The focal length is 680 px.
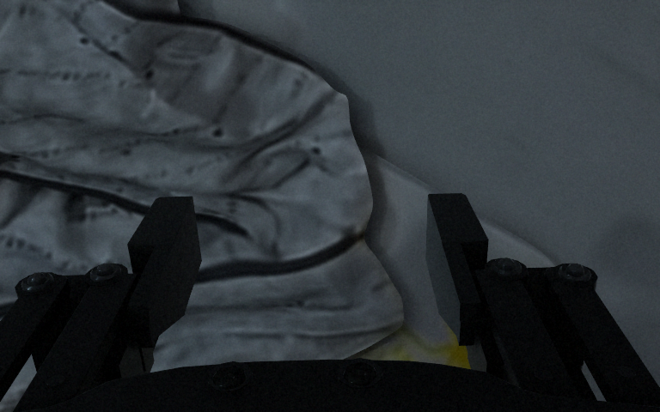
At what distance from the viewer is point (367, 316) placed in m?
0.184

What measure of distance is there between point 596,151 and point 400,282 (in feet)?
0.250

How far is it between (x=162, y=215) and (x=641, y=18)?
0.182 meters

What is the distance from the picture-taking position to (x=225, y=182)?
0.646 ft

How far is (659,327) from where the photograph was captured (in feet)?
0.628

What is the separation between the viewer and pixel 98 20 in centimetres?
21.4

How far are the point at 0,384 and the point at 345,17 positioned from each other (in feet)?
0.570

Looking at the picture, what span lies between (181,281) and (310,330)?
0.223ft

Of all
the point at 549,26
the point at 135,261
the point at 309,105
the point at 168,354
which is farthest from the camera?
the point at 549,26

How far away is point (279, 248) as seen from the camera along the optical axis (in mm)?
190

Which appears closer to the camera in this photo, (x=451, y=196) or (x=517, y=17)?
(x=451, y=196)

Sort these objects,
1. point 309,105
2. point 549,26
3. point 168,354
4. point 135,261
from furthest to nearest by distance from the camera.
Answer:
point 549,26 > point 309,105 > point 168,354 > point 135,261

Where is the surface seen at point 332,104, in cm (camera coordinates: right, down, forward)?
(0.1, -3.1, 20.7)

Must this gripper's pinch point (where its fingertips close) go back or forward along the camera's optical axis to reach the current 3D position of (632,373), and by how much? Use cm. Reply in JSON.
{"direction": "back", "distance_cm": 5.0}

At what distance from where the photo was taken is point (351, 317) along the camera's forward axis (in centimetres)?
18.4

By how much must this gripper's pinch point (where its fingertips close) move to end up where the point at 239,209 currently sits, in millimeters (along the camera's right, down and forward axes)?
(-22, -5, 61)

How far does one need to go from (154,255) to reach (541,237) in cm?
12.7

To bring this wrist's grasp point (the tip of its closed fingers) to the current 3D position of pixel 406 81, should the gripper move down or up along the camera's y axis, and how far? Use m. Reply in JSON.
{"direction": "up", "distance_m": 0.047}

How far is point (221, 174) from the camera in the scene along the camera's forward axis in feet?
0.648

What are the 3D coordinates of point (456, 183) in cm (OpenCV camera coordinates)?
(3.9, -0.7, 20.7)

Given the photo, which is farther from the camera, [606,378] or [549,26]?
[549,26]

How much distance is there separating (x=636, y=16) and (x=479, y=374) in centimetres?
19.3

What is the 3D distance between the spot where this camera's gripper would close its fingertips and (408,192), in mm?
74

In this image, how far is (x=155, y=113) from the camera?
203 millimetres

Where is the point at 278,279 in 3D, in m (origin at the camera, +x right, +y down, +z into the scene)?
(-0.014, 0.020, 0.186)

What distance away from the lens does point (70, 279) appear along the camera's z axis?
0.372 feet

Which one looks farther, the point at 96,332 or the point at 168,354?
the point at 168,354
